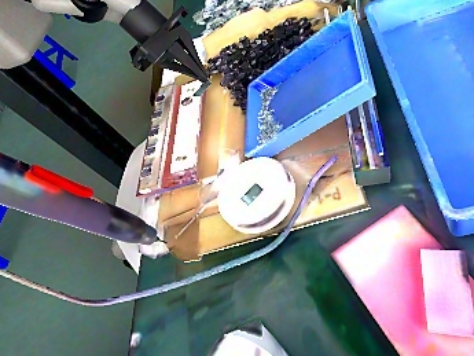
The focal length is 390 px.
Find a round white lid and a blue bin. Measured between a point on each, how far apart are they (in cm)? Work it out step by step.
Round white lid: at (260, 169), depth ≈ 54.9 cm
Blue bin: at (307, 103), depth ≈ 57.7 cm
Offset in the image plane ≈ 11.9 cm
Depth offset = 57.7 − 54.9 = 2.8 cm
Straight-line distance = √(offset in the image plane² + depth offset²) = √(11.9² + 2.8²) = 12.2 cm
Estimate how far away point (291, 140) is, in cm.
54.9
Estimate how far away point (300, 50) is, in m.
0.607
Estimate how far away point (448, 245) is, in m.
0.425
